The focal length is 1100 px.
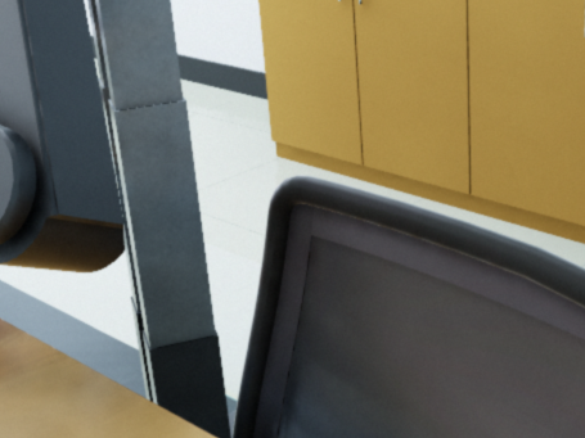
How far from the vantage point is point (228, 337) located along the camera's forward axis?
2489 millimetres

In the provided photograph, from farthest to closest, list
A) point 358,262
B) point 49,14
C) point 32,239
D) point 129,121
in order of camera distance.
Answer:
point 129,121 → point 358,262 → point 49,14 → point 32,239

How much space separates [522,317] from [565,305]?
0.040 metres

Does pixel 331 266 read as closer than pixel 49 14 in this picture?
No

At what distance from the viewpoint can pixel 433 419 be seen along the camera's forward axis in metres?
0.787

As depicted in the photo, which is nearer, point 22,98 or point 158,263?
point 22,98

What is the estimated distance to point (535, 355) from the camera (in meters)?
0.708

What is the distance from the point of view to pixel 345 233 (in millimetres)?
824

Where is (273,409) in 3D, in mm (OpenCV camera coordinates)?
(-16, 157, 907)

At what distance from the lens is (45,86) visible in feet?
2.441

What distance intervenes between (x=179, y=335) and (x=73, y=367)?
0.966 ft

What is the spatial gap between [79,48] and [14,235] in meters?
0.147

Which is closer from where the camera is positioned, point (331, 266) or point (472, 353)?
point (472, 353)

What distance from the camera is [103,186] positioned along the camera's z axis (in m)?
0.759

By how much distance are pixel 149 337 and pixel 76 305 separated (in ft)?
4.935

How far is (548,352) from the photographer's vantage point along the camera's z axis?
69.9 cm

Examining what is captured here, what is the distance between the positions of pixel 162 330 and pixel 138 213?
0.146m

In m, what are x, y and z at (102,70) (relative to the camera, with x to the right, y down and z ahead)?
(-0.208, -0.163, 1.218)

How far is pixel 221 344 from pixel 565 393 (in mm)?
1806

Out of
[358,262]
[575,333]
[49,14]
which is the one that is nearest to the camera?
[575,333]

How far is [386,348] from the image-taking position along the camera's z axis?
81.6 cm

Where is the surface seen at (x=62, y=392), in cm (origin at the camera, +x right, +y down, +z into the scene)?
(-19.3, 14.6, 93.1)

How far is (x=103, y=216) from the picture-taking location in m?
0.749
